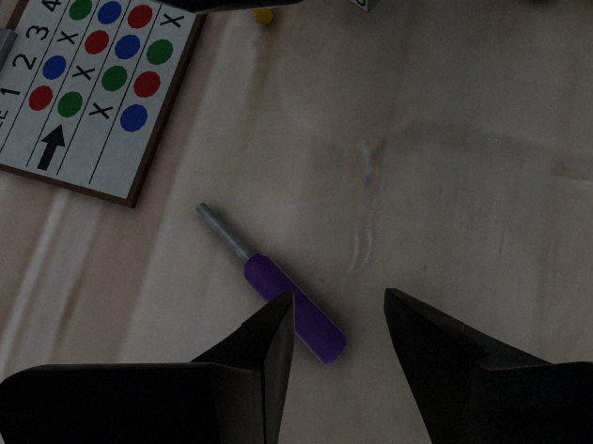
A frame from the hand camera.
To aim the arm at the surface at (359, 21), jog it 2 centimetres to the right and 15 centimetres up.
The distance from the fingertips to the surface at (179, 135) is 17 centimetres.
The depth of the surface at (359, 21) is 19 centimetres.
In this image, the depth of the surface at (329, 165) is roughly 18 centimetres.
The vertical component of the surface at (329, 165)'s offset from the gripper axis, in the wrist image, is 5 centimetres up.
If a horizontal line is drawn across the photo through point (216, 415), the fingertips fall above it.
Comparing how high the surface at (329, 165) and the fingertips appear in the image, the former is higher.
